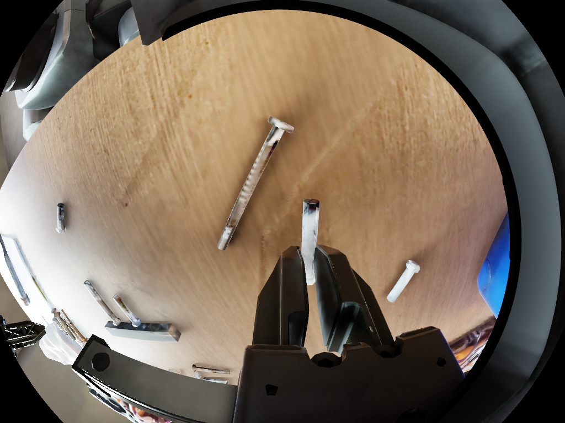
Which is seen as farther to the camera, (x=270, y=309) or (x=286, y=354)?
(x=270, y=309)

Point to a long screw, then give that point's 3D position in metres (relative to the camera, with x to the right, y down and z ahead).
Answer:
[259, 168], at (-0.011, -0.021, 0.101)

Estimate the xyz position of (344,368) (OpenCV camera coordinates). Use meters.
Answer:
(0.009, 0.022, 0.023)

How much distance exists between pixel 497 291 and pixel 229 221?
0.226 metres

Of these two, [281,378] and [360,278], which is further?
[360,278]

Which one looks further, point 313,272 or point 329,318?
point 313,272

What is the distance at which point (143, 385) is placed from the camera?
0.075ft

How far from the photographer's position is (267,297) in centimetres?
6.7

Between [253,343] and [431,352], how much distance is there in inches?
1.74

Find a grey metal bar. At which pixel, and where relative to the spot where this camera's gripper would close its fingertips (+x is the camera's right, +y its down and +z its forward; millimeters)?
[129, 330], offset (-178, 109, 49)

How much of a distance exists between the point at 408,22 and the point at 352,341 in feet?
0.237

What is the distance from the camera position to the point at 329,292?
0.222ft

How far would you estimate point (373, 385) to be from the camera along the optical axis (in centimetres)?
2.0

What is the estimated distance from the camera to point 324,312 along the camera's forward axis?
2.83 inches

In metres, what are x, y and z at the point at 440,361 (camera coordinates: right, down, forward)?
(0.025, 0.024, 0.021)

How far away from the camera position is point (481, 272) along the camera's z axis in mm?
131

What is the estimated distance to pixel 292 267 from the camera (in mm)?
72

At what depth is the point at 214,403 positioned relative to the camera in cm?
2.3
